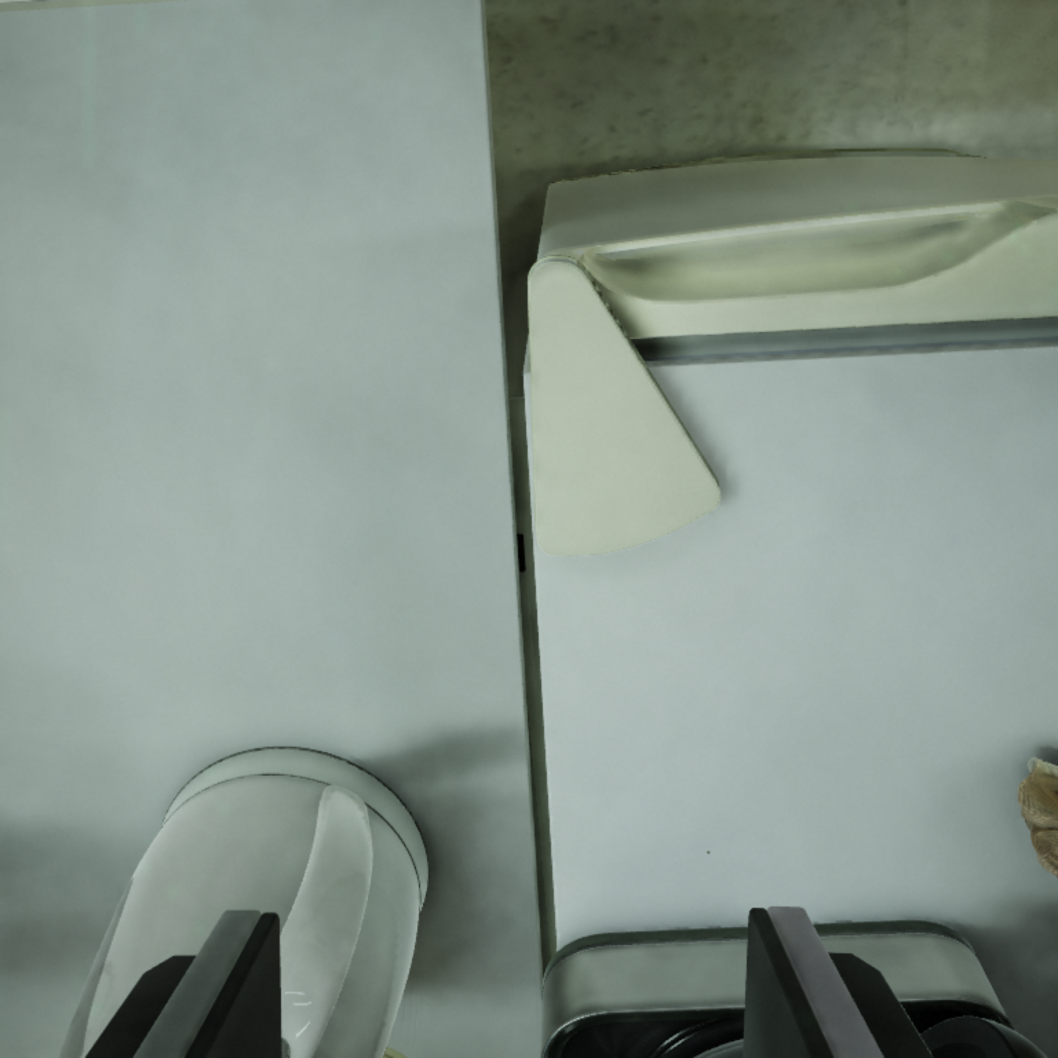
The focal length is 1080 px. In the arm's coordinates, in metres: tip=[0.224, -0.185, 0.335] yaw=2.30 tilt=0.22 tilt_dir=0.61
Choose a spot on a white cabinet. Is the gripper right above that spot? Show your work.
White cabinet: pixel (860, 288)
Where the gripper would land: (544, 427)
Offset right in the picture ~ 0.118 m
Offset up in the picture ~ 0.049 m
Picture right, in the arm's axes = (cos(yaw), sin(yaw)) = (cos(2.30), sin(2.30)) = (-0.666, 0.746)
Picture up, in the arm's axes = (-sin(yaw), cos(yaw)) = (-0.746, -0.666)
Move = offset right * picture right + offset up * picture up = 0.118 * (-0.666, 0.746) + 0.049 * (-0.746, -0.666) = (-0.115, 0.055) m
Target = tip + move = (0.224, -0.185) + (-0.115, 0.055) = (0.109, -0.130) m
Length of the move = sqrt((-0.115)**2 + 0.055**2) = 0.127 m
Lined up (within 0.02 m)? 0.127 >= 0.02, so no
